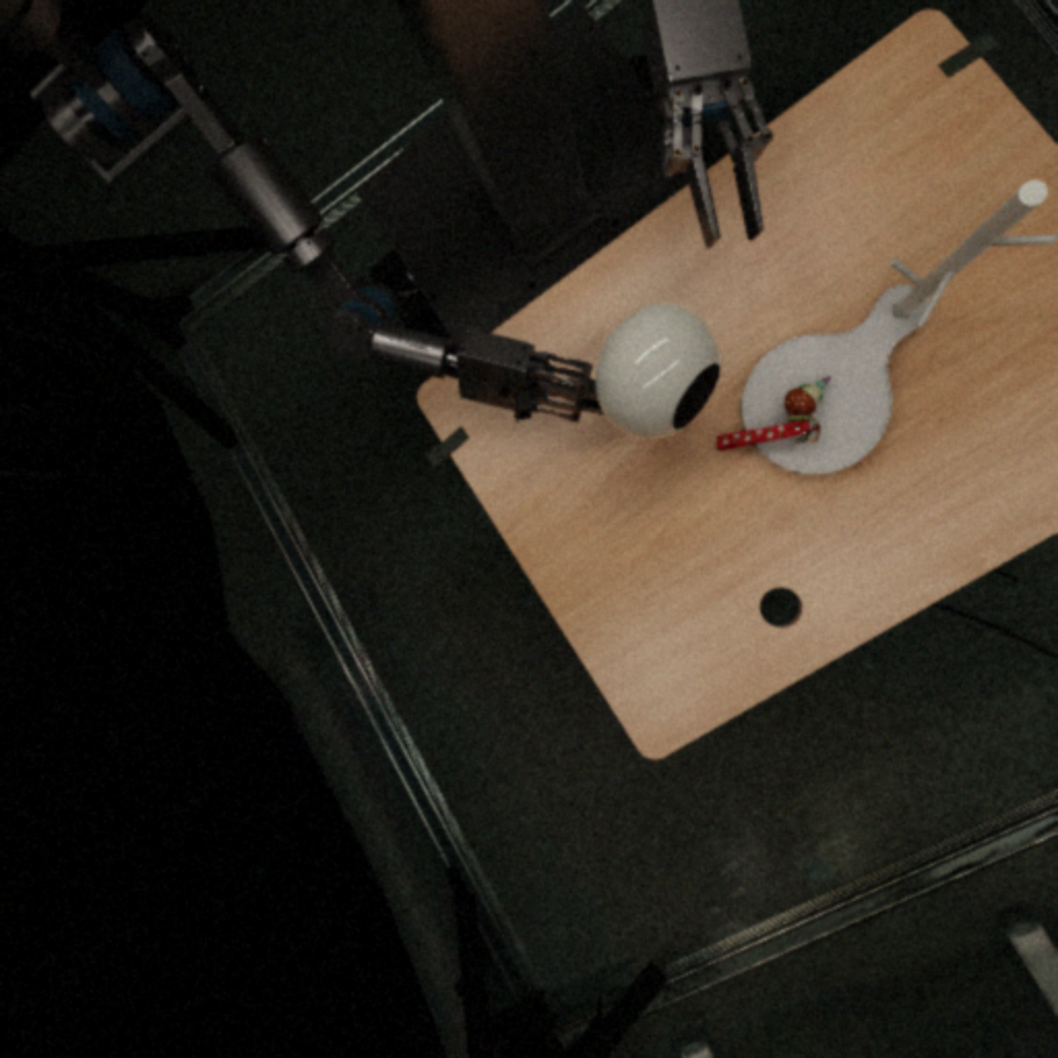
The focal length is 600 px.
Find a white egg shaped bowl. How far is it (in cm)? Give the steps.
Location: (656, 360)
Opposite edges: (616, 425), (698, 315)
Apparent size = √((698 - 616)² + (425 - 315)²) = 137 px
Physical size ≈ 13.3 cm
Distance = focal length × physical size / apparent size = 600 × 13.3 / 137 = 58.2 cm
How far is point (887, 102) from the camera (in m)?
0.72
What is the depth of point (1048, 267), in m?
0.68
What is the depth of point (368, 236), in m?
1.56
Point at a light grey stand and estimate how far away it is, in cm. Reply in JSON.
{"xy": [854, 381], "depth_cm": 71.1}
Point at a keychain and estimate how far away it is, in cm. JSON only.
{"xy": [798, 408], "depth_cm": 69.3}
